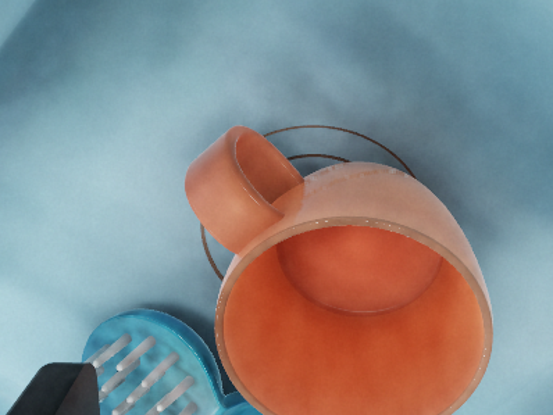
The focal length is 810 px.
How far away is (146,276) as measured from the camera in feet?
0.707

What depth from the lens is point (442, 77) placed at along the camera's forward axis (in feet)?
0.595

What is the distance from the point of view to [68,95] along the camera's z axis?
191 mm

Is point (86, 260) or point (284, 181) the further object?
point (86, 260)

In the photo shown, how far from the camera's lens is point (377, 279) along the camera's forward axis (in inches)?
8.13

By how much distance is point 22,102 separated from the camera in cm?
19.2

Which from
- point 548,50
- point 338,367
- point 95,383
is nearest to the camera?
point 95,383

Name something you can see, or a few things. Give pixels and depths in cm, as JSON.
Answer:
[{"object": "orange cup", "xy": [335, 299], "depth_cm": 21.1}]

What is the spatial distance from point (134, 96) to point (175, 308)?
0.199 feet

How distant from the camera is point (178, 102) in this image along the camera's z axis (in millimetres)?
190

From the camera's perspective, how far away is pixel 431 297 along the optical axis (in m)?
0.202

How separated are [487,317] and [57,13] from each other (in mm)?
112

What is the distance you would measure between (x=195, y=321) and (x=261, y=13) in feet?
0.285

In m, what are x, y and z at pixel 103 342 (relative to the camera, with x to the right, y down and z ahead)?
(-0.044, 0.034, 0.215)

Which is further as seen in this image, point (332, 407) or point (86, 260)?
point (86, 260)

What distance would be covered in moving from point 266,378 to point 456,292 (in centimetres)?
4.9

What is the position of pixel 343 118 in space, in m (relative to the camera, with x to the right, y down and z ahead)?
(0.016, -0.021, 0.189)

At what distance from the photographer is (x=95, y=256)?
0.699 feet
